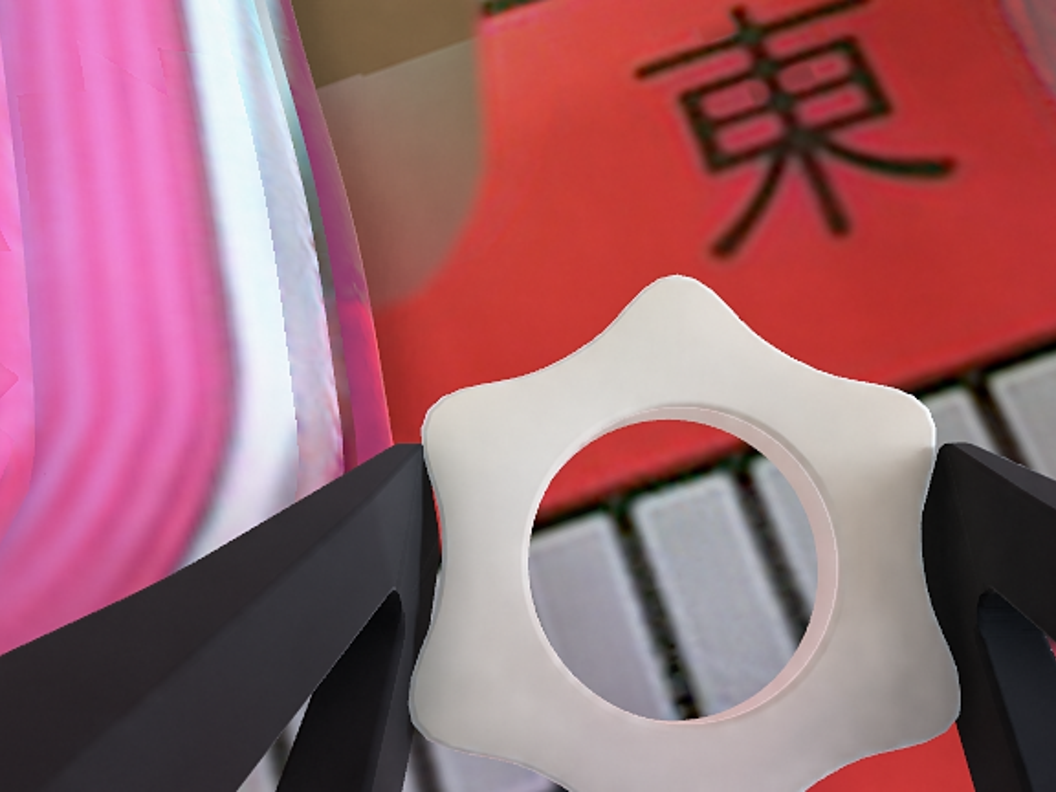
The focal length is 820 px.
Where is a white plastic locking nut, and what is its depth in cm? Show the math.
Pixel: (868, 618)
Endpoints: (441, 533), (921, 533)
Span in pixels = 921 - 441 = 480 px
Physical span: about 4.6 cm
Distance = focal length * physical span / span in pixels = 820 * 4.6 / 480 = 7.9 cm
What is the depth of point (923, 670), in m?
0.076
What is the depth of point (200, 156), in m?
0.138
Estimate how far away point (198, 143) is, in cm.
13.9
